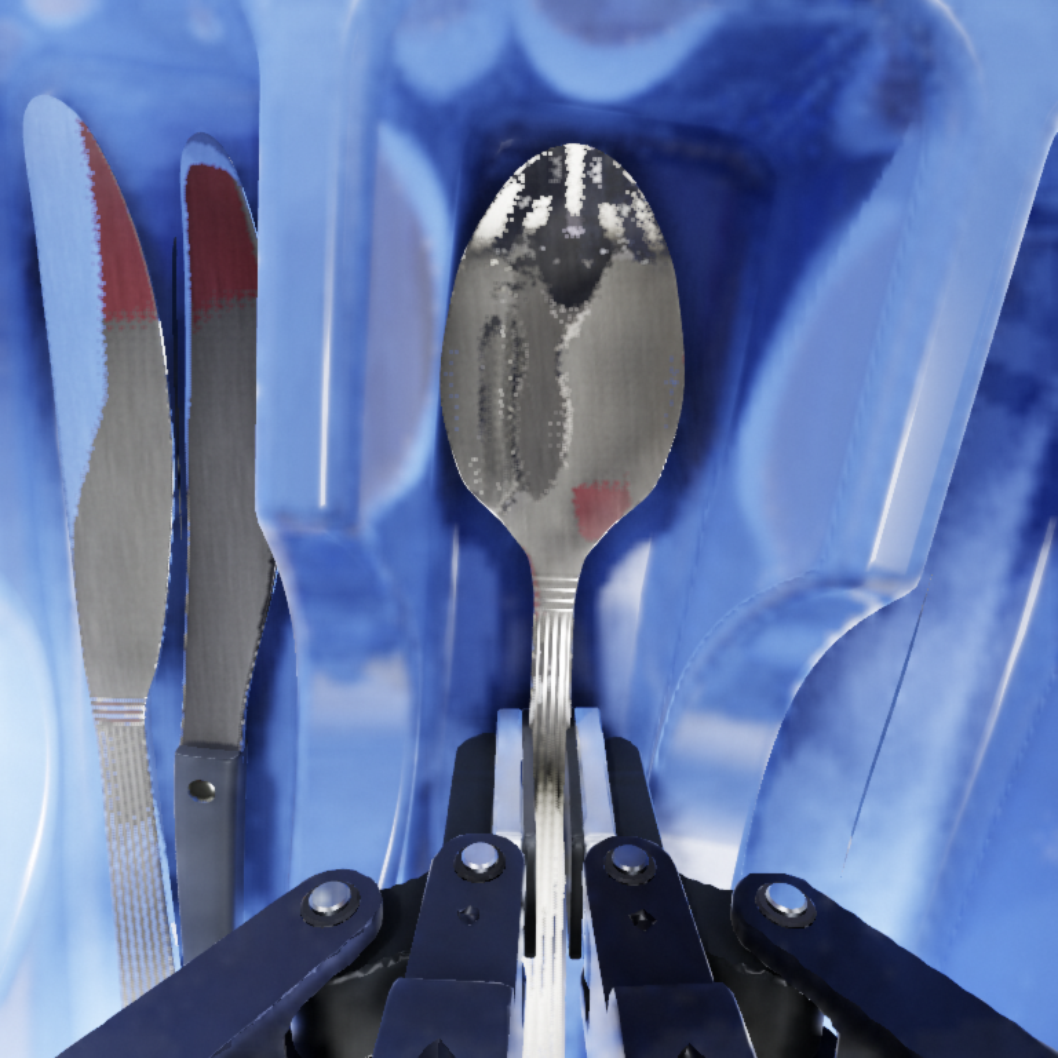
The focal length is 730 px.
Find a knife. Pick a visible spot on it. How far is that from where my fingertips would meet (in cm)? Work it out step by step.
Where the fingertips would meet: pixel (546, 752), depth ≈ 14.1 cm
Knife: pixel (76, 194), depth ≈ 11.2 cm
Forward = object depth - fingertip depth = 11.2 - 14.1 = -2.9 cm
Right of the fingertips ≈ -7.3 cm
Down from the fingertips ≈ -9.4 cm
Straight-line distance = sqrt(forward^2 + right^2 + down^2) = sqrt((-2.9)^2 + (-7.3)^2 + (-9.4)^2) = 12.2 cm
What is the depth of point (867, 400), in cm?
8.1
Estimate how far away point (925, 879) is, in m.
0.15
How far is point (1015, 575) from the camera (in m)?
0.13
